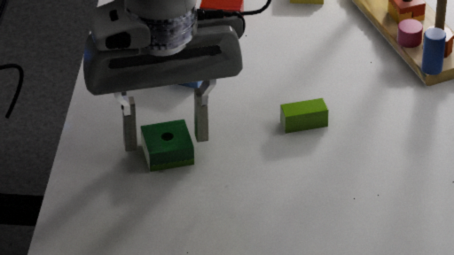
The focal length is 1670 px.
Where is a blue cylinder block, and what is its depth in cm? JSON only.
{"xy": [439, 36], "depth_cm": 226.5}
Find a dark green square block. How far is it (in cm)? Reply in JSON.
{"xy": [159, 148], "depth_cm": 216.7}
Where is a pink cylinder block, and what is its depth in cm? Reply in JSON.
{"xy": [410, 35], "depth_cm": 233.1}
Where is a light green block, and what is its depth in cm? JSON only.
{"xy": [316, 115], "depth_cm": 222.6}
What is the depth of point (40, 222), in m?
2.10
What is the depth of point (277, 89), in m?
2.31
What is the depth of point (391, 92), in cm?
230.0
